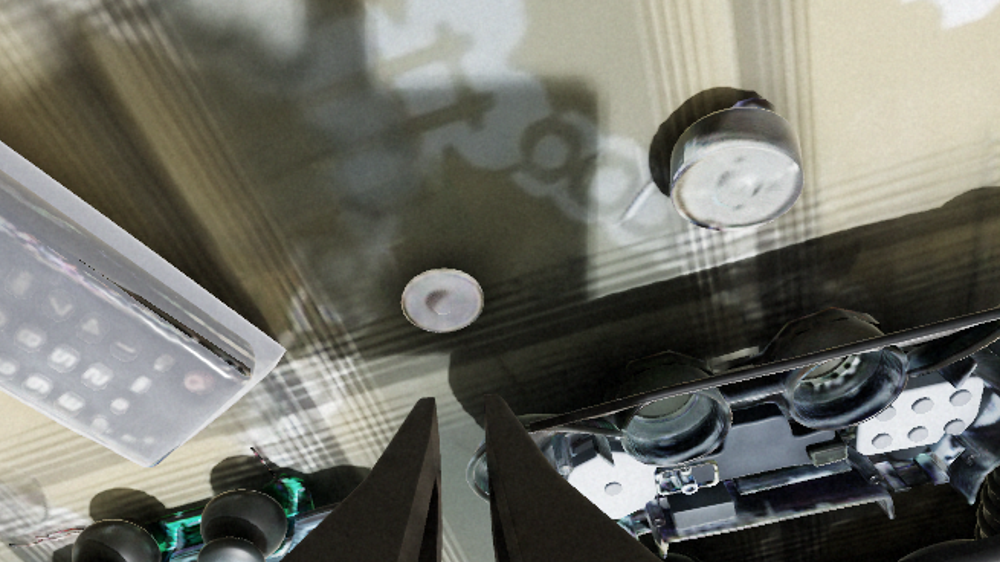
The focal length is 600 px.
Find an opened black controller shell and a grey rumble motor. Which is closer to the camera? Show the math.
Opened black controller shell: pixel (961, 406), depth: about 17.3 cm
Grey rumble motor: pixel (759, 179), depth: about 12.7 cm
Compare the depths: 12.7 < 17.3
Closer to the camera: grey rumble motor
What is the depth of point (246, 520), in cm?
18.0
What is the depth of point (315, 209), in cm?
15.2
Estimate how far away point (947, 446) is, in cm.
17.7
